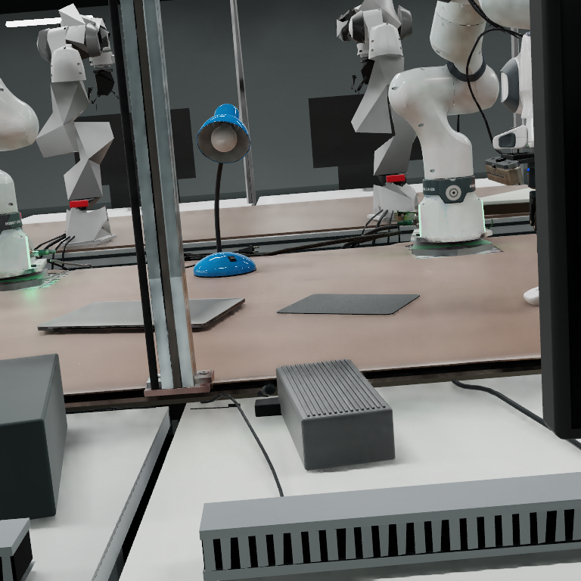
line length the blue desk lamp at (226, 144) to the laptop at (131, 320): 0.51 metres
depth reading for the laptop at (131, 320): 1.50 metres
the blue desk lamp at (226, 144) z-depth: 1.86 metres
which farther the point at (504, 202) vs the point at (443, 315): the point at (504, 202)
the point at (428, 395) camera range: 1.06 metres
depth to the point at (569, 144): 0.48 metres
